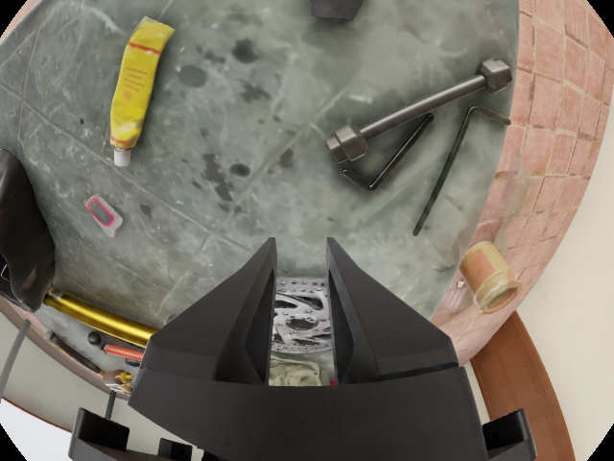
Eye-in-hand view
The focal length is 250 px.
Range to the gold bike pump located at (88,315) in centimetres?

about 23.9 centimetres

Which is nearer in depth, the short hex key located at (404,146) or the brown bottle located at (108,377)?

the short hex key

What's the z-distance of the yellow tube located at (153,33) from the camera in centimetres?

about 8.7 centimetres

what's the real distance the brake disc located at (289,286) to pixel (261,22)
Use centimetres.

about 20.3 centimetres

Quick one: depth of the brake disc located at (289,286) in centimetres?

about 22.2 centimetres

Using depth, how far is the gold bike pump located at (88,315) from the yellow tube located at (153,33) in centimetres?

about 35.0 centimetres

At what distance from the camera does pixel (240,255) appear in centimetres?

about 20.7 centimetres

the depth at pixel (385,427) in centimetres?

about 3.2 centimetres

